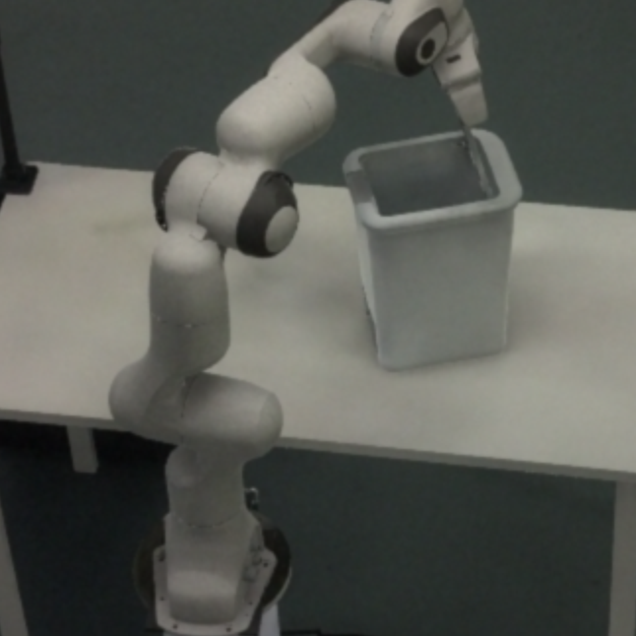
> Can you tell me whether the point at (381, 583) or the point at (186, 319) is closer to the camera?
the point at (186, 319)
> Can you tell me whether the point at (558, 481) or the point at (418, 369) is closer to the camera?
the point at (418, 369)
> Can you tell me whether the point at (140, 186) or the white trash can @ (418, 221) is closer to the camera?
the white trash can @ (418, 221)
